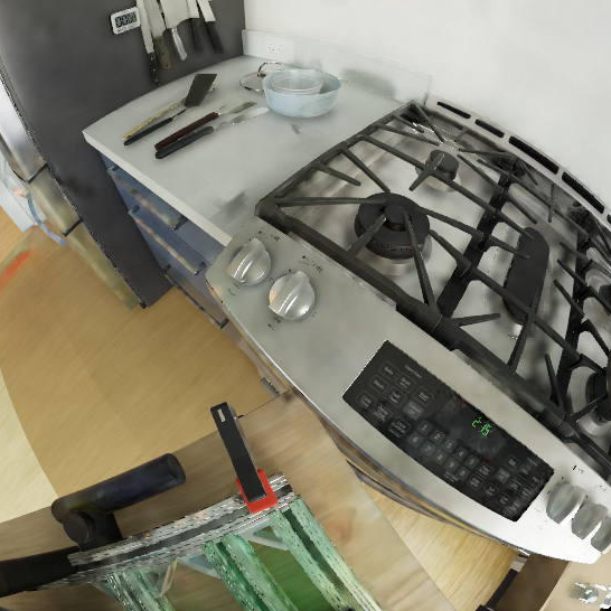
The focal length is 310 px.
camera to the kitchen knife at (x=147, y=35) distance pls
20.5 in
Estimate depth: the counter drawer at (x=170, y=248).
26.8 in
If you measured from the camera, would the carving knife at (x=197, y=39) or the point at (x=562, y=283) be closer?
The point at (x=562, y=283)
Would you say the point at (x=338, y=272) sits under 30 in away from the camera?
Yes
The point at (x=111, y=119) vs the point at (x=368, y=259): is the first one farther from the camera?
Yes
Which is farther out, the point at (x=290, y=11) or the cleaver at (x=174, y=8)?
The point at (x=290, y=11)
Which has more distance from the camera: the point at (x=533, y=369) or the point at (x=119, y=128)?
The point at (x=119, y=128)
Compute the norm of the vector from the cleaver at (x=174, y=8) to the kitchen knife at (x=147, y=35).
4.5 in
